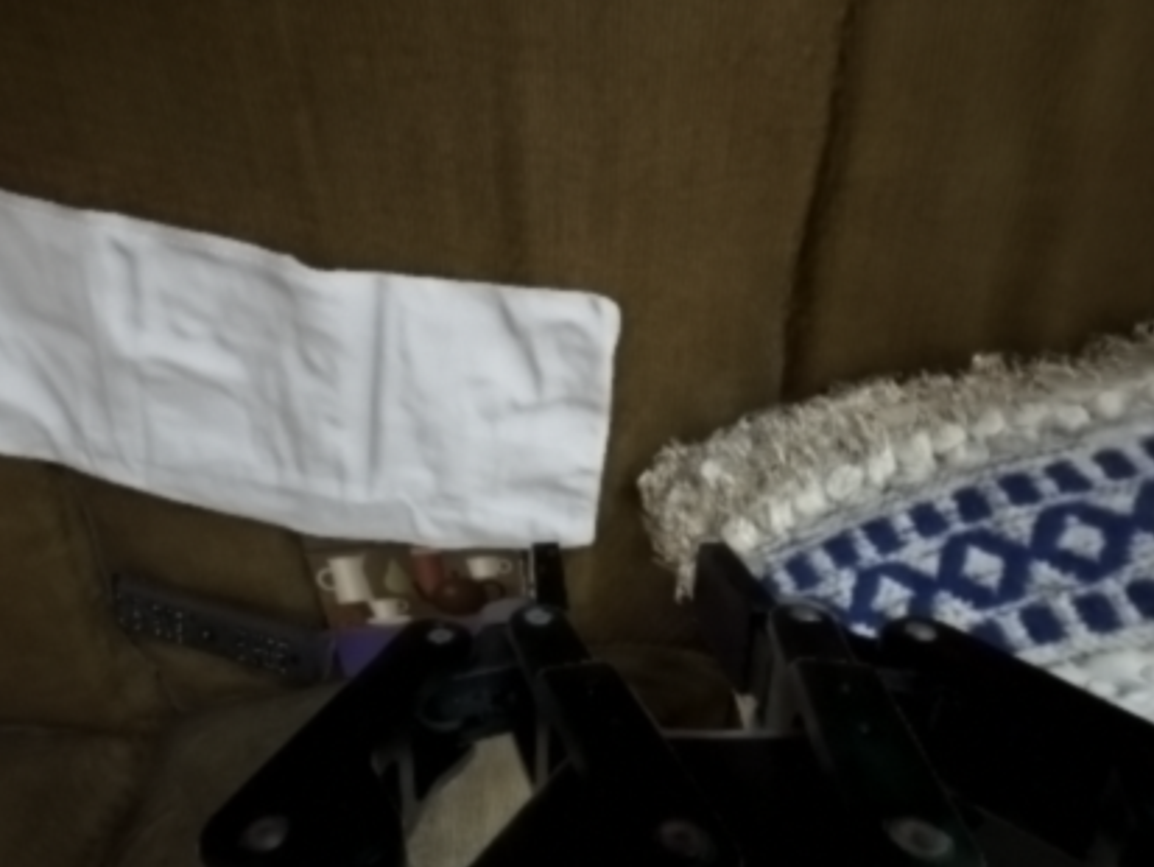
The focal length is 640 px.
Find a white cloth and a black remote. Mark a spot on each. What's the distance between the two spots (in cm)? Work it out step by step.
White cloth: pixel (417, 440), depth ≈ 41.3 cm
Black remote: pixel (199, 630), depth ≈ 49.5 cm
Gap across the image ≈ 22.6 cm
Depth gap = 49.5 − 41.3 = 8.2 cm
Straight-line distance = √(gap across the image² + depth gap²) = √(22.6² + 8.2²) = 24.0 cm
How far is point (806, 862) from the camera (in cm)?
7.3
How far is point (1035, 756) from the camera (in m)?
0.097
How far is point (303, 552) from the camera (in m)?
0.482
